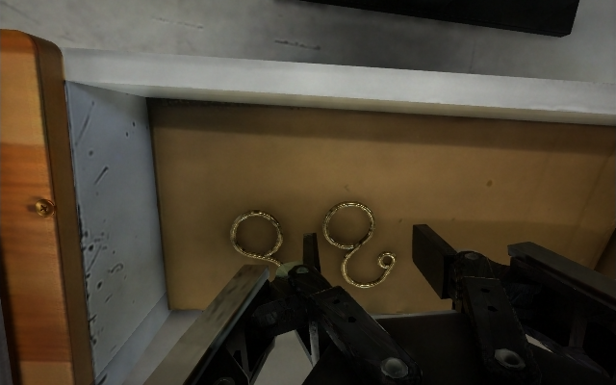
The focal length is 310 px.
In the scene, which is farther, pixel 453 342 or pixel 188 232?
pixel 188 232

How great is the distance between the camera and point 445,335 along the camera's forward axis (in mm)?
86

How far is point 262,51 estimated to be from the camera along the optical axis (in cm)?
64.6

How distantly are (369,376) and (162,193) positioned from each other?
0.177 m

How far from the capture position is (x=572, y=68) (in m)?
0.667

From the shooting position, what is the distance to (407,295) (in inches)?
9.33

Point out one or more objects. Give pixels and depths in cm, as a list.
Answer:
- curled metal hook (357, 244): 21.8 cm

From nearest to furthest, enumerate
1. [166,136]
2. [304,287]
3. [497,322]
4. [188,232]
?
1. [497,322]
2. [304,287]
3. [166,136]
4. [188,232]

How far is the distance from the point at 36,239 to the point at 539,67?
0.860m

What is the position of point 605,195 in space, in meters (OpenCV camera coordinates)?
(0.204, 0.002, 0.212)

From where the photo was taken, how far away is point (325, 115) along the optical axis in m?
0.187

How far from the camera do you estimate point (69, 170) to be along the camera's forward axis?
124 mm

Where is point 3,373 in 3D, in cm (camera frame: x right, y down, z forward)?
(-12.2, 7.3, 12.5)

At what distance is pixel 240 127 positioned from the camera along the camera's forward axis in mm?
191

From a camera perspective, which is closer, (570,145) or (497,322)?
(497,322)

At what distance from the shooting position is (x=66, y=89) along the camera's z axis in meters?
0.120

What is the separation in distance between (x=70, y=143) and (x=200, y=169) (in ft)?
0.261

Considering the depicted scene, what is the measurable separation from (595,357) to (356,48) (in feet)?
2.152
